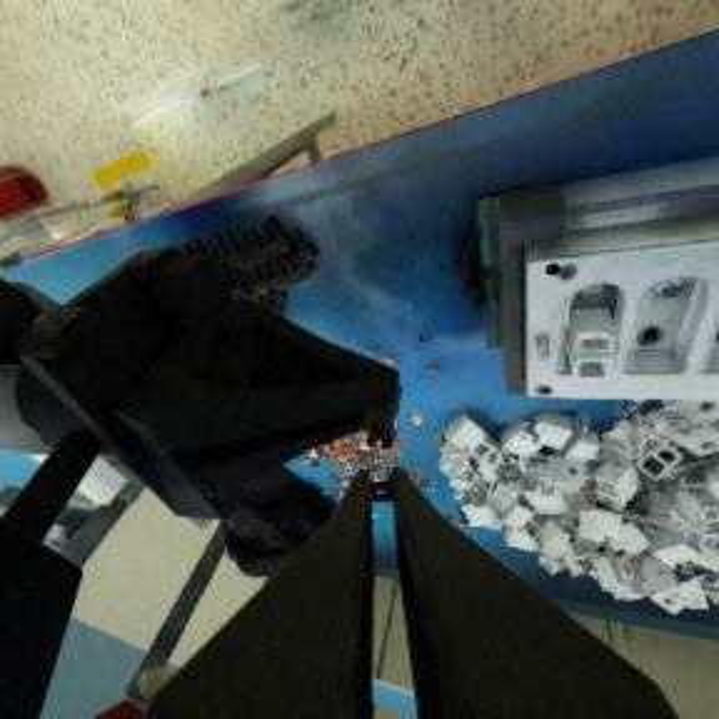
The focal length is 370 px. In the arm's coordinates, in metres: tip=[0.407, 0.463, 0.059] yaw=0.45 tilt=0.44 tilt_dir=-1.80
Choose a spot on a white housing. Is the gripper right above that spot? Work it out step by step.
White housing: at (712, 510)
Going straight down, the gripper lands at: (443, 249)
Offset right in the image ≈ 0.197 m
Offset up in the image ≈ -0.154 m
Image right, in the arm's axes = (cos(yaw), sin(yaw)) = (cos(0.45), sin(0.45)) = (0.900, 0.435)
Image up, in the arm's axes = (-sin(yaw), cos(yaw)) = (-0.435, 0.900)
Move = offset right × image right + offset up × image up = 0.197 × (0.900, 0.435) + (-0.154) × (-0.435, 0.900) = (0.244, -0.053) m
New position = tip + move = (0.407, 0.463) + (0.244, -0.053) = (0.651, 0.410) m
Distance to move = √(0.244² + (-0.053)²) = 0.250 m
Lined up (within 0.02 m)? 0.250 ≥ 0.02, so no
